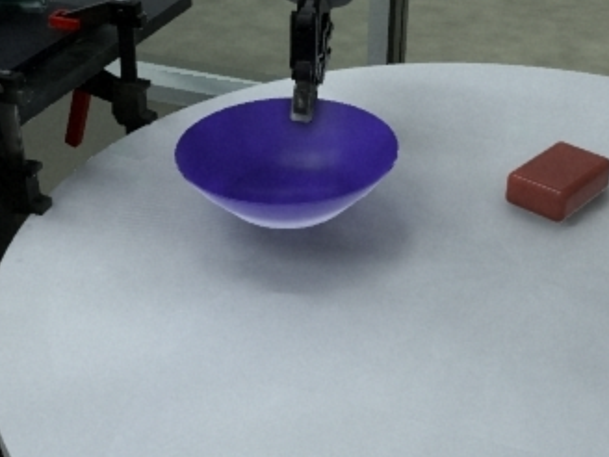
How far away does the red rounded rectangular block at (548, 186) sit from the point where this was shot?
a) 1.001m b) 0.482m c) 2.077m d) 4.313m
a
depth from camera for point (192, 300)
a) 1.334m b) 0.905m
b
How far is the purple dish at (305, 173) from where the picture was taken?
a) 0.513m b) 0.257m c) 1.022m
c
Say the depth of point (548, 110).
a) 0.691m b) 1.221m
b
